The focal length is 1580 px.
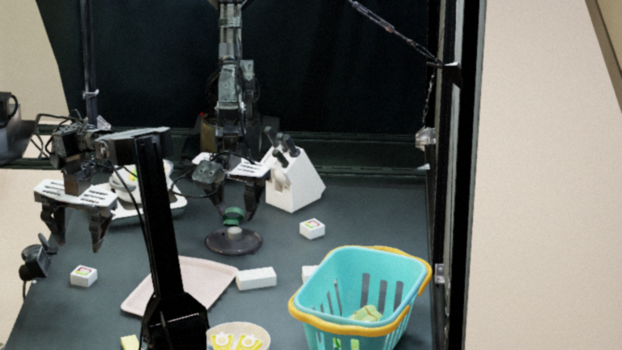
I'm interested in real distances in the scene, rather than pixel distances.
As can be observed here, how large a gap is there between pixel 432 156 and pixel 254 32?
477mm

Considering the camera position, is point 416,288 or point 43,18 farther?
point 43,18

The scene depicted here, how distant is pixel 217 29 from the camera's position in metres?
3.48

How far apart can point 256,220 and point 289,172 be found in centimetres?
11.9

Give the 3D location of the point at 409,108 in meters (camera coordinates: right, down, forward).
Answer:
(0.216, -0.147, 3.483)

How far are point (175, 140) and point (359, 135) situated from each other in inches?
16.15

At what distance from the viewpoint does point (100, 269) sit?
9.837 ft

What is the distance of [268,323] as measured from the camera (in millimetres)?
2831

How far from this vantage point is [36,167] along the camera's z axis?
3.38m

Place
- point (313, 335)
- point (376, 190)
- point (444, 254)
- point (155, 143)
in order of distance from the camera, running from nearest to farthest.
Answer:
point (155, 143), point (313, 335), point (444, 254), point (376, 190)

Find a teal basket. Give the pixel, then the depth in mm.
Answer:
(396, 269), 2799 mm

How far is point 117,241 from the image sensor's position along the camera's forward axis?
3.10 meters

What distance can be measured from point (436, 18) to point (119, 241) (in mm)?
829

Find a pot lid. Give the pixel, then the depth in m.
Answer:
[219,245], 3.064 m

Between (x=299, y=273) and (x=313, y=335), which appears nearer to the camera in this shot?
(x=313, y=335)

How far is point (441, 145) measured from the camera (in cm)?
283.4

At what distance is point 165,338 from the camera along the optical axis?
2.46 metres

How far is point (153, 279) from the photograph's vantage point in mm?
2486

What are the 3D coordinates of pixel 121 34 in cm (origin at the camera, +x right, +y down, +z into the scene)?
(-41.1, -30.4, 342.8)

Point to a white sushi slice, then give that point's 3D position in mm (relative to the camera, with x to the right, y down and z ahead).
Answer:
(82, 279), at (-424, 194, 2932)
